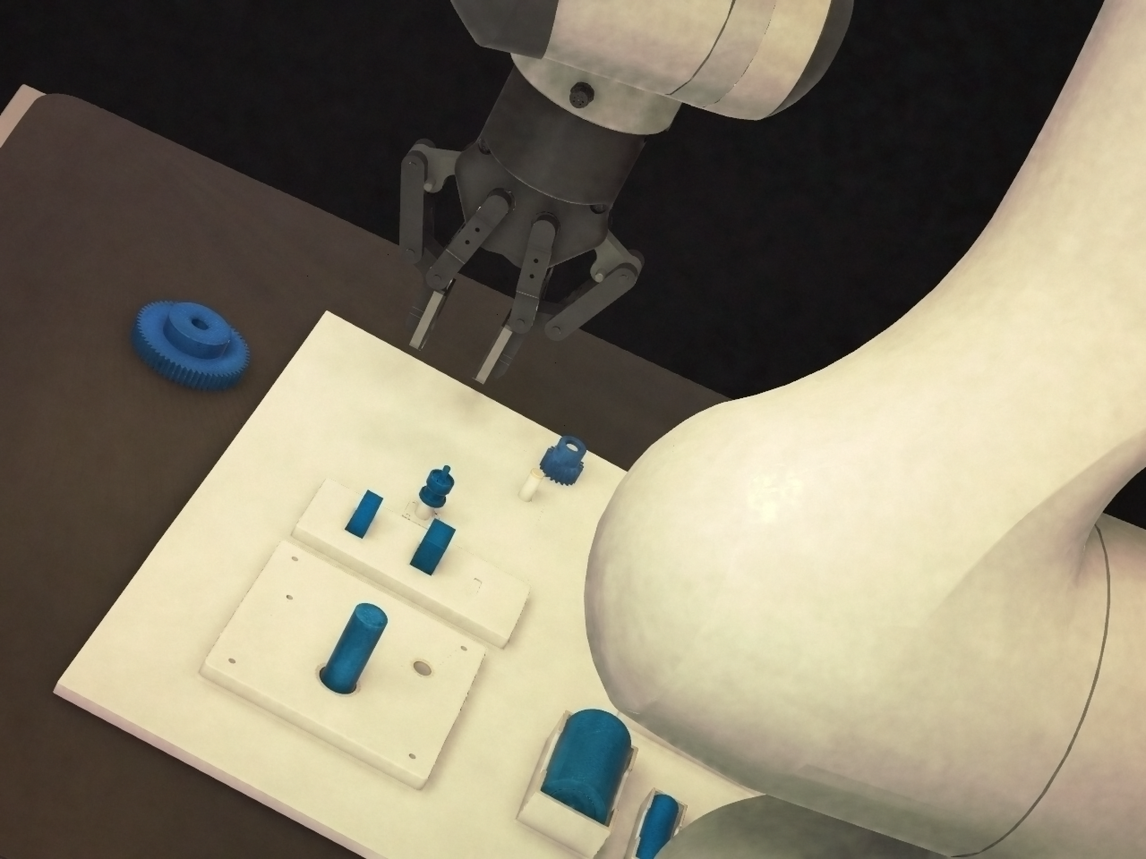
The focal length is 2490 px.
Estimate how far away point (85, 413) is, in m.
1.217
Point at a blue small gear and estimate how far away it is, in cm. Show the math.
Location: (568, 461)
Opposite edges: (554, 479), (576, 438)
Span in pixels = sqrt((576 - 554)^2 + (479 - 438)^2) = 47 px
Physical span ≈ 2.5 cm
Depth = focal length * physical span / span in pixels = 2490 * 2.5 / 47 = 132.4 cm
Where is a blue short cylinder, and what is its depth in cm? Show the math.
Location: (355, 641)
Opposite edges: (333, 691), (375, 605)
Span in pixels = sqrt((375 - 333)^2 + (691 - 605)^2) = 96 px
Physical span ≈ 4.5 cm
Depth = focal length * physical span / span in pixels = 2490 * 4.5 / 96 = 116.7 cm
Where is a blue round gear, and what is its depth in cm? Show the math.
Location: (203, 352)
Opposite edges: (135, 321), (246, 368)
Span in pixels = sqrt((246 - 135)^2 + (368 - 321)^2) = 121 px
Physical span ≈ 6.2 cm
Depth = focal length * physical span / span in pixels = 2490 * 6.2 / 121 = 127.6 cm
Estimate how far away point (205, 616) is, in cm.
112.6
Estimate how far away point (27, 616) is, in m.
1.083
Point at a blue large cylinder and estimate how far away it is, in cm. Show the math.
Location: (590, 783)
Opposite edges: (554, 750), (622, 774)
Span in pixels = sqrt((622 - 554)^2 + (774 - 750)^2) = 72 px
Physical span ≈ 3.2 cm
Depth = focal length * physical span / span in pixels = 2490 * 3.2 / 72 = 110.7 cm
